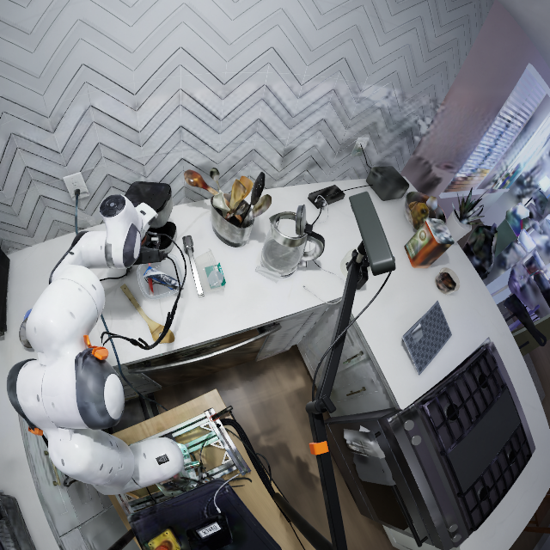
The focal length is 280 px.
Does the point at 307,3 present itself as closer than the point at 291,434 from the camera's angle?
Yes

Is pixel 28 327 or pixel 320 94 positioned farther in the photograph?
pixel 320 94

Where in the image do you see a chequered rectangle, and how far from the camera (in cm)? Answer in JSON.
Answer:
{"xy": [430, 339], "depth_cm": 100.9}

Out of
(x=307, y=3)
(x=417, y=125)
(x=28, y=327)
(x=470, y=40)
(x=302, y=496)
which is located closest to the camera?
(x=28, y=327)

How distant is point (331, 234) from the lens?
123.6 centimetres

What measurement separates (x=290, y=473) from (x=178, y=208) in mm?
1652

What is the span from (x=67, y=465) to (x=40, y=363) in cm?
16.0

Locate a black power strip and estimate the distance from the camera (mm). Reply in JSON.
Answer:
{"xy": [327, 196], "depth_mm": 1314}

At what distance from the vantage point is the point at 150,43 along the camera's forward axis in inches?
21.21

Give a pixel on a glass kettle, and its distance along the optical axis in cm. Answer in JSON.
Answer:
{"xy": [287, 243], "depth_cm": 89.5}

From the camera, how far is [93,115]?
25.40 inches

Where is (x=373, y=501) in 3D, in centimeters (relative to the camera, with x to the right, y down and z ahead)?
(54.5, 125.5, 110.0)

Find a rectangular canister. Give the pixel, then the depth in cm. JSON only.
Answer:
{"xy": [434, 243], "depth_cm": 107.5}

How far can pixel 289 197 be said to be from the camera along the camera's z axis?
131.2 centimetres

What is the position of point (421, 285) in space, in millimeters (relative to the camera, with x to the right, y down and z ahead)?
(696, 51, 1187)

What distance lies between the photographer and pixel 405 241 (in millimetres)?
1319

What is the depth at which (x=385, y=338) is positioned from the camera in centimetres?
101.3

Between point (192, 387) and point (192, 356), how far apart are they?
67.0 cm

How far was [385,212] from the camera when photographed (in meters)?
1.402

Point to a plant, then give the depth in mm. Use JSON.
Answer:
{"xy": [457, 220], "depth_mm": 1276}

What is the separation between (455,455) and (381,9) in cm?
170.8

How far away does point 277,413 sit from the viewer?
1622 mm
